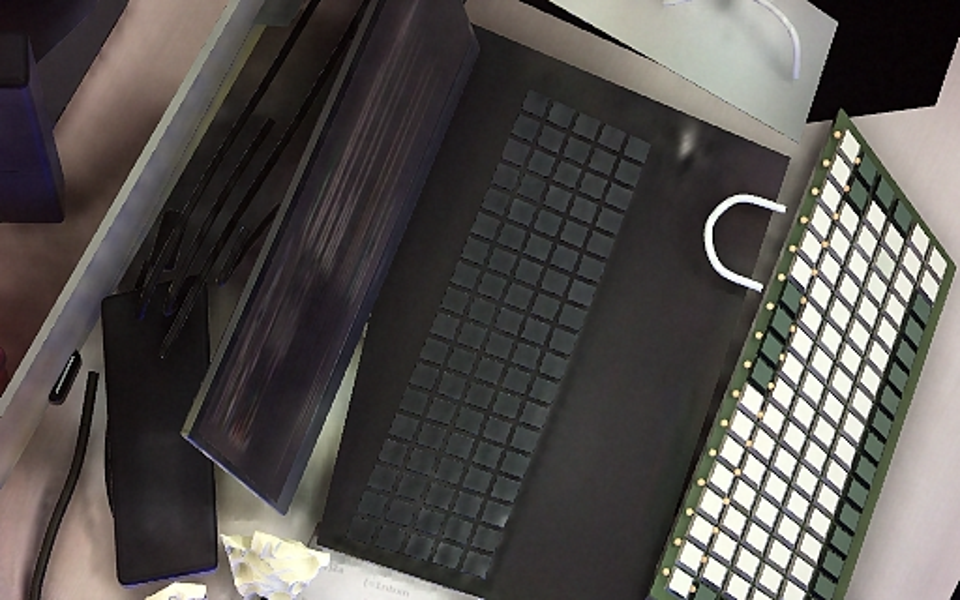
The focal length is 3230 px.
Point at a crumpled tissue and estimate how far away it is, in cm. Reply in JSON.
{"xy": [270, 555], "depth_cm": 207.9}
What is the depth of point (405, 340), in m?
2.153
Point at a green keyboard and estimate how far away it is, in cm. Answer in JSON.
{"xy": [764, 524], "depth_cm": 213.2}
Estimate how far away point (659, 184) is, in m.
2.188
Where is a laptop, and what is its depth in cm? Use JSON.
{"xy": [495, 355], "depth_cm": 215.4}
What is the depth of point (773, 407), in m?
2.143
